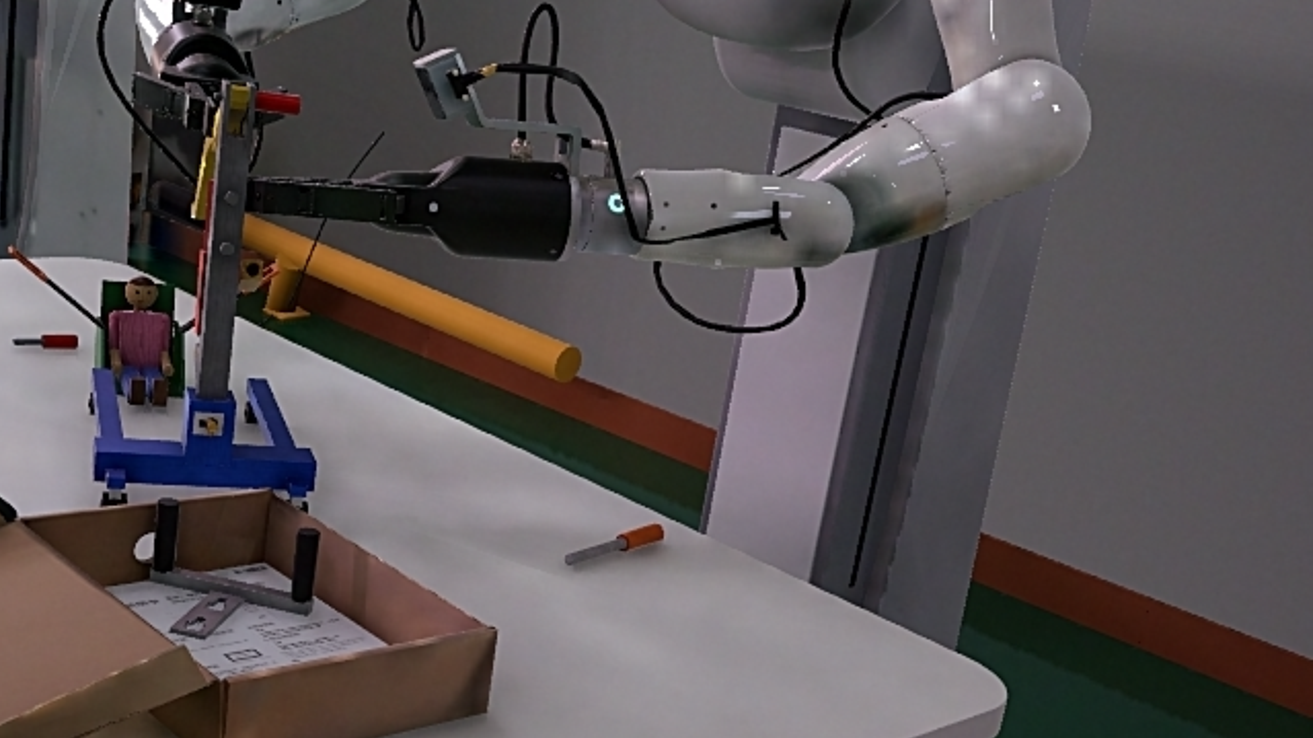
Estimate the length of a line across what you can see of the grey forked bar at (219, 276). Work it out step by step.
Actual size ~ 18.1 cm
Endpoints: (208, 398), (233, 133)
Size in the image = sqrt((233 - 208)**2 + (398 - 133)**2) = 266 px
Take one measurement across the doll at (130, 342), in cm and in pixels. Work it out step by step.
Actual size ~ 4.9 cm
Endpoints: (109, 344), (167, 339)
Size in the image = sqrt((167 - 109)**2 + (344 - 339)**2) = 58 px
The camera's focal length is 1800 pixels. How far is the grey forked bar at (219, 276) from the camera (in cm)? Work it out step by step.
Depth = focal length * actual size / size in the image = 1800 * 18.1 / 266 = 122.5 cm
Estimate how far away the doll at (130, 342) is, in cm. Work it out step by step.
Depth = focal length * actual size / size in the image = 1800 * 4.9 / 58 = 152.1 cm
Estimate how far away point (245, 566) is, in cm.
116.6
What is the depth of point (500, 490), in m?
1.404
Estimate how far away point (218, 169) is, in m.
1.188
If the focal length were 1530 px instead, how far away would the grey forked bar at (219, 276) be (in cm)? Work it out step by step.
Depth = focal length * actual size / size in the image = 1530 * 18.1 / 266 = 104.1 cm
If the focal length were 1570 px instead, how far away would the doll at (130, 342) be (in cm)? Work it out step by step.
Depth = focal length * actual size / size in the image = 1570 * 4.9 / 58 = 132.6 cm
